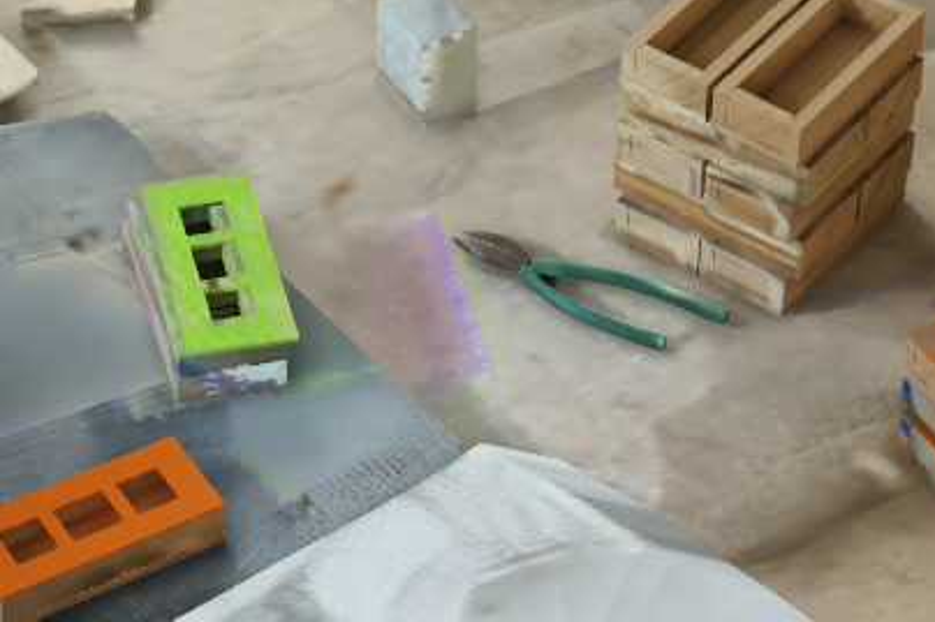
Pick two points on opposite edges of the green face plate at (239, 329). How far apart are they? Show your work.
Actual size ≈ 8.4 cm
Opposite edges: (167, 278), (270, 248)
Size in pixels = √((270 - 167)² + (278 - 248)²) = 107 px
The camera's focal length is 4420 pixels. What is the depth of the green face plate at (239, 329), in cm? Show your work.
Distance from the camera = focal length × actual size / size in pixels = 4420 × 8.4 / 107 = 347.0 cm
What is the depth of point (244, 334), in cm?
334.4
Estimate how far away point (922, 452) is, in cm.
338.7
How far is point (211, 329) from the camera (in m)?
3.346
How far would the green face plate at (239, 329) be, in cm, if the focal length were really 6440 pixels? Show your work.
Distance from the camera = focal length × actual size / size in pixels = 6440 × 8.4 / 107 = 505.6 cm
